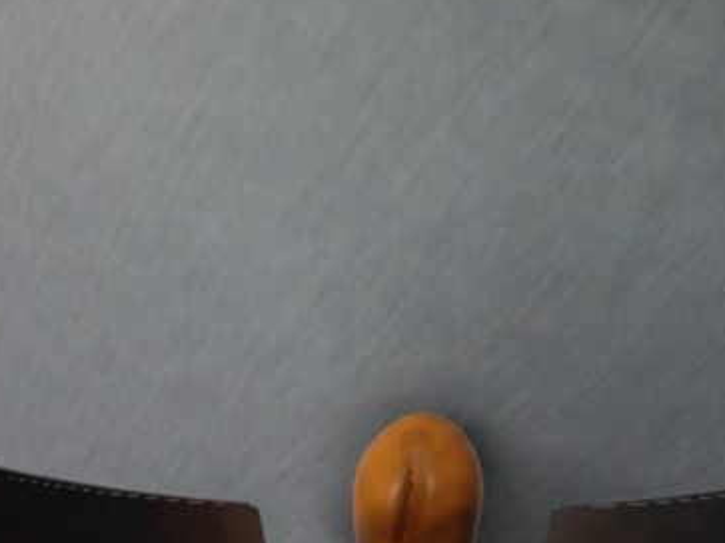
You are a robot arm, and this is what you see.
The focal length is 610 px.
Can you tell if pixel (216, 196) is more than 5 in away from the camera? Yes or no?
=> no
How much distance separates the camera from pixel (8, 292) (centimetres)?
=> I'd estimate 9 cm.
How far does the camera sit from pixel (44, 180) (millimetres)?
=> It's 85 mm away.
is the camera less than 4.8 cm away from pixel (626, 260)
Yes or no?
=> no
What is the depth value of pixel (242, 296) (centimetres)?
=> 9 cm from the camera.
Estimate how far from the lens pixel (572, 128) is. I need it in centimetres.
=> Its depth is about 8 cm.
